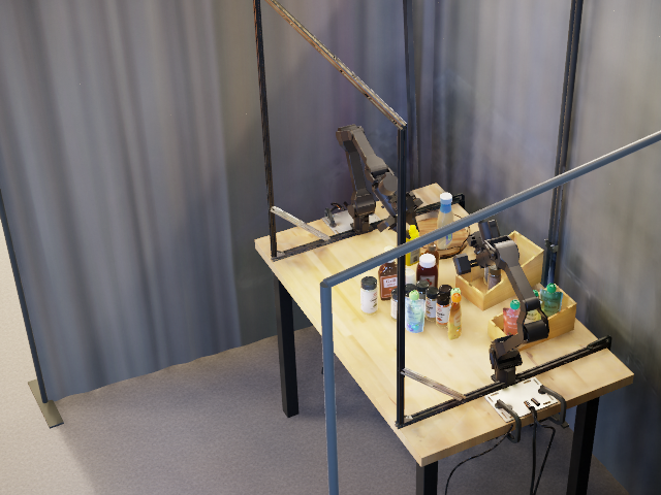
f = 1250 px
**Would the orange capped baby food pouch seen at (454, 329) be farther from the viewpoint than the spot at pixel (305, 88)? Return JSON.**
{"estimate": false}

**please estimate depth for the spot at pixel (186, 64)
[metres] Return JSON.**
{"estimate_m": 4.44}

**I'd like to know which is nearer the camera: the spot at pixel (422, 408) or the spot at pixel (156, 302). Return JSON.**
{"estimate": "spot at pixel (422, 408)"}

**Could you estimate how much farther the spot at pixel (180, 217) is from the camera than the spot at pixel (388, 184)? [metres] Return JSON.**
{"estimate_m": 0.67}

**What is the distance between the camera and the spot at pixel (625, 488)? [metres] Return JSON.**
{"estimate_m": 4.57}

**What's the straight distance from the orange capped baby food pouch seen at (454, 329) over to the spot at pixel (388, 184)? [metres] Return JSON.**
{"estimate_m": 0.53}

